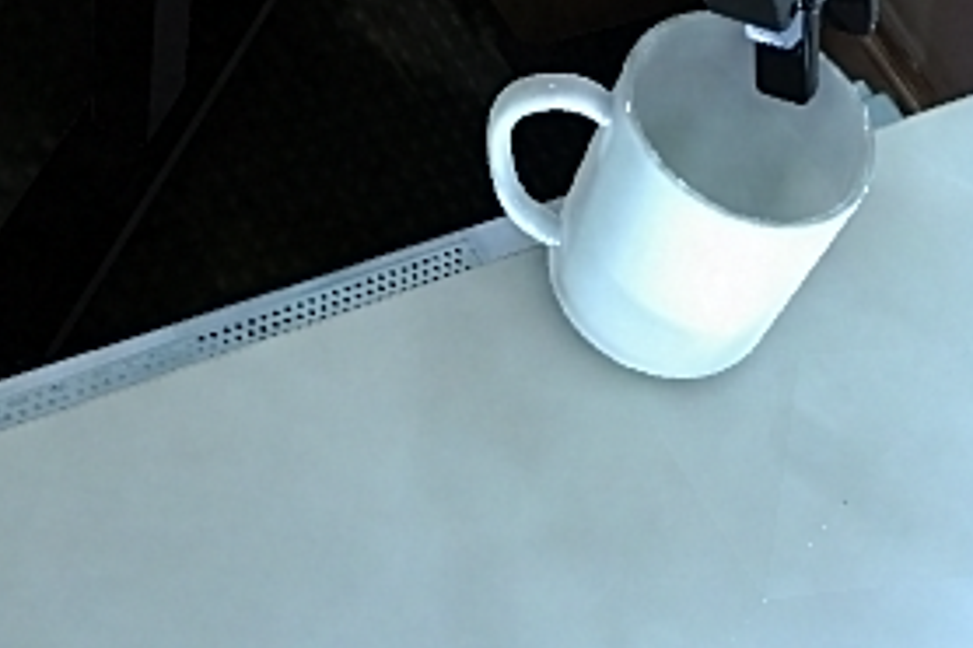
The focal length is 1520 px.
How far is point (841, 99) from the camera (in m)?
0.54
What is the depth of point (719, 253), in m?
0.51
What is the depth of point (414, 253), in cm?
76.9
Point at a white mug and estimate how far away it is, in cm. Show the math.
Position in the image: (691, 134)
Endpoints: (549, 266), (853, 89)
Apparent size = √((853 - 549)² + (266 - 89)²) = 352 px
Physical size ≈ 12.7 cm
Depth = focal length · physical size / apparent size = 1520 · 12.7 / 352 = 54.8 cm
